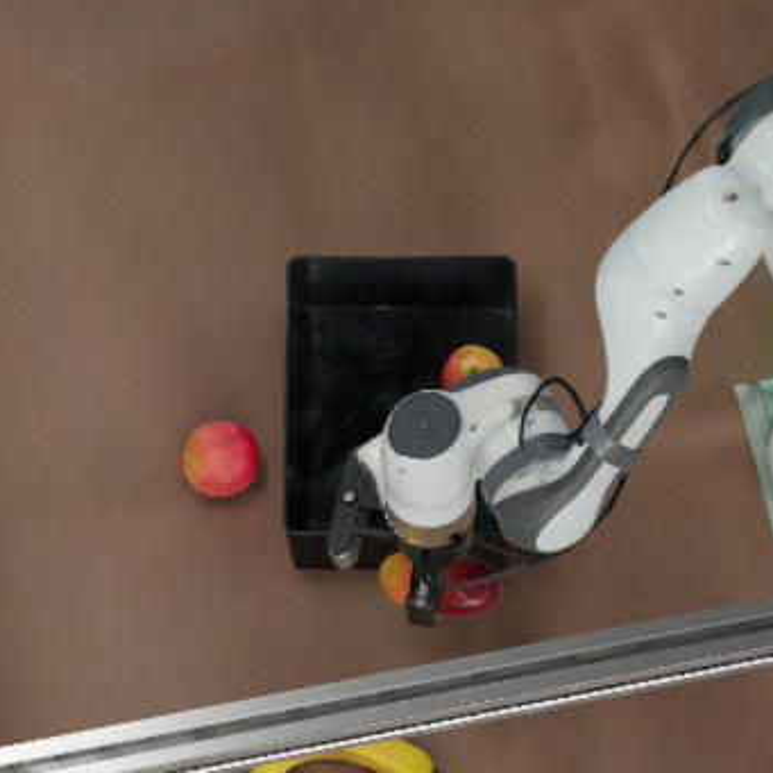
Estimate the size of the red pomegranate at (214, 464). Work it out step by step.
Physical size ≈ 8.2 cm
Edges: (194, 487), (247, 429)
Apparent size = √((247 − 194)² + (487 − 429)²) = 79 px
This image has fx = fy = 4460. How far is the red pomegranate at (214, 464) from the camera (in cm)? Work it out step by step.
Distance from the camera = focal length × physical size / apparent size = 4460 × 8.2 / 79 = 462.9 cm
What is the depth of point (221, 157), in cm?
488.3
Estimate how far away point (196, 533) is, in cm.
466.6
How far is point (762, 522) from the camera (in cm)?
466.0
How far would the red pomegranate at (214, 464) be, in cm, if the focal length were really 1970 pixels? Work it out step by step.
Distance from the camera = focal length × physical size / apparent size = 1970 × 8.2 / 79 = 204.5 cm
